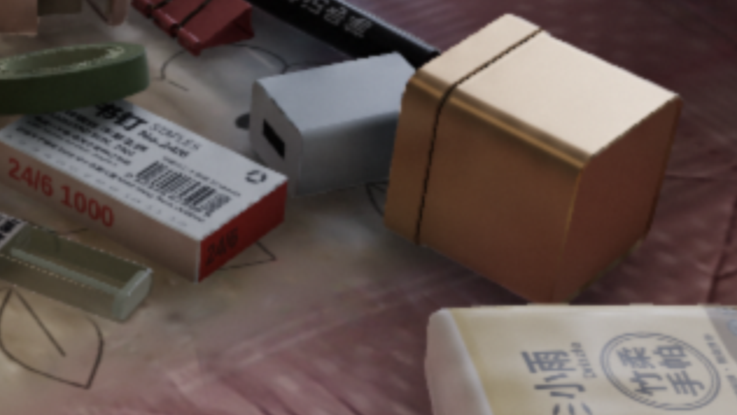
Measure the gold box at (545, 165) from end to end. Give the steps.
Real size ≈ 5.9 cm
Edge pixels: (492, 279), (596, 58)
Apparent size = √((596 − 492)² + (279 − 58)²) = 244 px
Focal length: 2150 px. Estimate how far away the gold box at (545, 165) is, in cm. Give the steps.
Depth = focal length × real size / apparent size = 2150 × 5.9 / 244 = 52.0 cm
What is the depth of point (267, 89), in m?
0.560
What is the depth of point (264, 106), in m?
0.562
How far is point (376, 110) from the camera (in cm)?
55.3
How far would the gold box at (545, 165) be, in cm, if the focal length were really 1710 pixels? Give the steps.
Depth = focal length × real size / apparent size = 1710 × 5.9 / 244 = 41.3 cm
